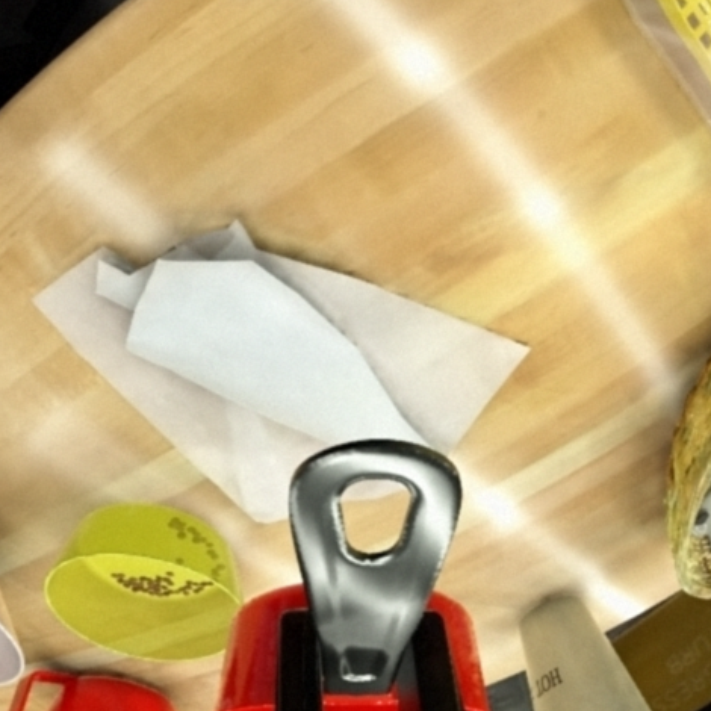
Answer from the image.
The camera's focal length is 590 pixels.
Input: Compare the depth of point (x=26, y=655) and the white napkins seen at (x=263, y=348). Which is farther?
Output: point (x=26, y=655)
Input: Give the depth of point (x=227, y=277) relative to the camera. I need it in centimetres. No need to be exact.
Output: 23 centimetres
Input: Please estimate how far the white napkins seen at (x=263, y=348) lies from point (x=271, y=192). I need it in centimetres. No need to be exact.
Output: 7 centimetres
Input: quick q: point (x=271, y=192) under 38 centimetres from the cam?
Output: yes
